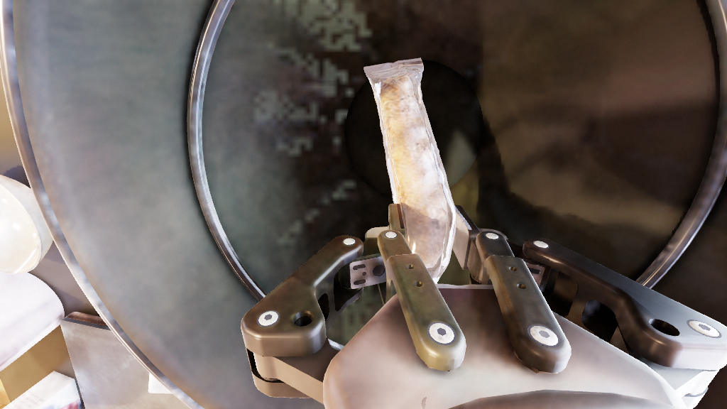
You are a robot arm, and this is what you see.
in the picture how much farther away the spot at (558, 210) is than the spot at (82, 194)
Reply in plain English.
Estimated 3.7 in.

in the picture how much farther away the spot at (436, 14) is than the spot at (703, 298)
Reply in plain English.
Estimated 3.5 in.

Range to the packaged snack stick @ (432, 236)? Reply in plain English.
Roughly 5.9 in from the viewpoint.

